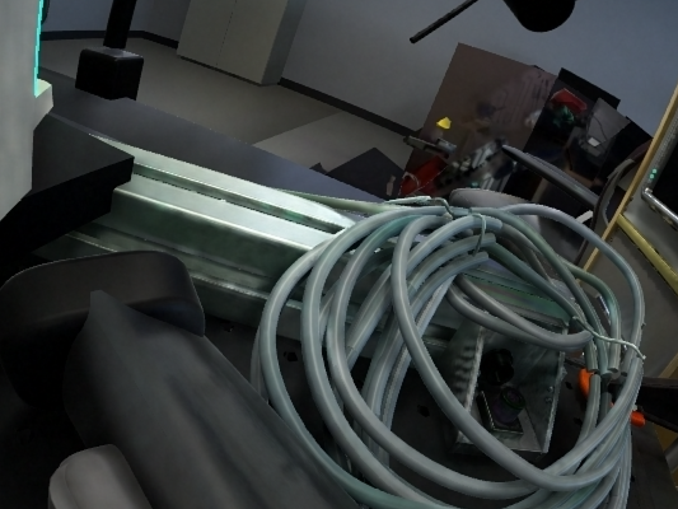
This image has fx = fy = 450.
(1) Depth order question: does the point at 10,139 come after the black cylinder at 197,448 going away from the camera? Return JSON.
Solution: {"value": true}
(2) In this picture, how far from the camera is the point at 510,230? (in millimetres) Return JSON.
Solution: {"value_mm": 170}
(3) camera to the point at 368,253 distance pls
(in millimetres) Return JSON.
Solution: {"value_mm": 124}
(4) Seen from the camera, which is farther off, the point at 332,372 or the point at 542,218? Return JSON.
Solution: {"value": "point at 542,218"}
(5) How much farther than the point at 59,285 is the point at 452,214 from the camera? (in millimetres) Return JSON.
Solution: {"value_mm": 75}
